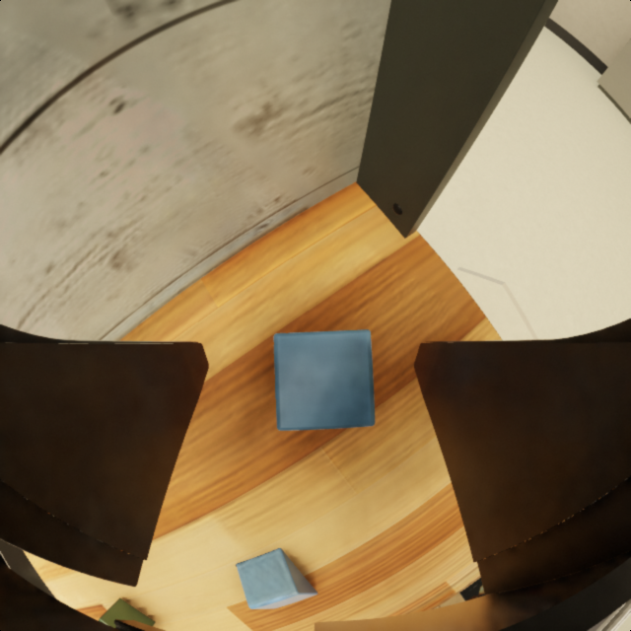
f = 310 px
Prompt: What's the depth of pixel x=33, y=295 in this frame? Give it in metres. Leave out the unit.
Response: 0.076

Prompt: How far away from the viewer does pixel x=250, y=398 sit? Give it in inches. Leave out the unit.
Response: 5.7

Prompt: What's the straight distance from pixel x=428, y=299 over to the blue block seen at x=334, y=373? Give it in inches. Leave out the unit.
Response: 3.5

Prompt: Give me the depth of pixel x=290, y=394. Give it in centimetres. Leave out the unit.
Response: 8.7

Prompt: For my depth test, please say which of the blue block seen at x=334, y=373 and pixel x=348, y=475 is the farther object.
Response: pixel x=348, y=475

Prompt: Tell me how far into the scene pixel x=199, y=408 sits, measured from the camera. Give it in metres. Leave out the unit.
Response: 0.143

